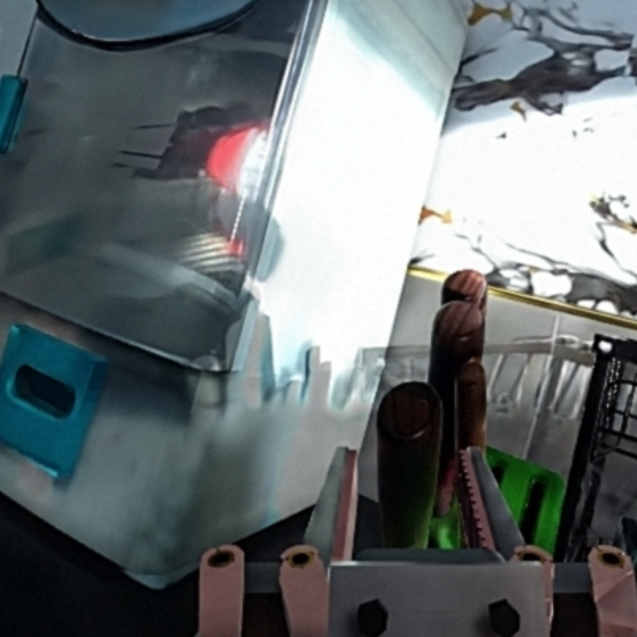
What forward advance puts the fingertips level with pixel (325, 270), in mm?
Around 394 millimeters.
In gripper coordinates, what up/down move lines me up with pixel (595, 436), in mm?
Down 81 millimeters.
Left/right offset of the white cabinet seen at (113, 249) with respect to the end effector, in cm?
Left 25.6 centimeters.
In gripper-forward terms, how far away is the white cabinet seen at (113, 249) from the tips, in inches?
Around 12.6 inches.
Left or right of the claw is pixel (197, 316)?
Left.
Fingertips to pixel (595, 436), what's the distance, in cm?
Around 25.4 centimeters.
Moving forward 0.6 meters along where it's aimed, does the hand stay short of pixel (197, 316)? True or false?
False.
